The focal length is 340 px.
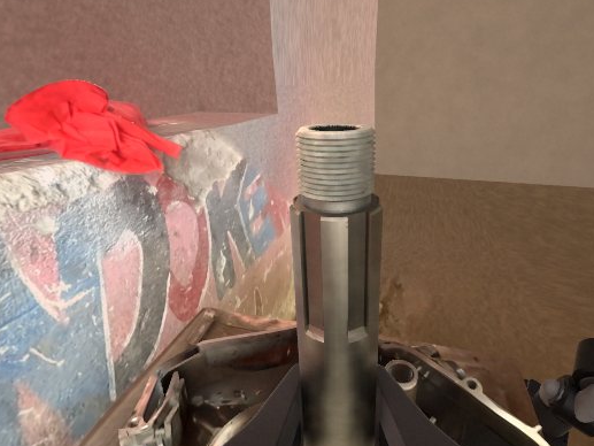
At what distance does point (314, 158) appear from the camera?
0.065m

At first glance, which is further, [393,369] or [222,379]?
[222,379]

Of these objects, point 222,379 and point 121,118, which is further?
point 121,118

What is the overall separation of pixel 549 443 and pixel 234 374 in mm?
501

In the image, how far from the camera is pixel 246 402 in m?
0.293

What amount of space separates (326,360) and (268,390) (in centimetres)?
25.2

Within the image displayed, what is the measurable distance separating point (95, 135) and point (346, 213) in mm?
485

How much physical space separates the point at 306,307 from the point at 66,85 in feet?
1.561

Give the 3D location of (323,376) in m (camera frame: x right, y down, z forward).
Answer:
(0.007, 0.036, 0.082)

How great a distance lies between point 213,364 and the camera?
0.310 m

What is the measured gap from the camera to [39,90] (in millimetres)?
413

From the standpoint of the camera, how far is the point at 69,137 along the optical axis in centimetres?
44.2

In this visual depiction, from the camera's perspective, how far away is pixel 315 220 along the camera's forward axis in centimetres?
6.8

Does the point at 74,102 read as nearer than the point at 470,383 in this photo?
No

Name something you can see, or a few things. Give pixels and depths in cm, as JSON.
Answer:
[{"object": "red cloth", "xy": [72, 130], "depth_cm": 45.1}, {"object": "long gear shaft", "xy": [318, 218], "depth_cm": 6.8}]

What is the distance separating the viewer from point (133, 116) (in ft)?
1.876

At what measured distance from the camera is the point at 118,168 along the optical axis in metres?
0.459

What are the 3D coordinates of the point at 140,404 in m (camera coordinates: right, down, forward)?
(-0.107, 0.125, 0.251)
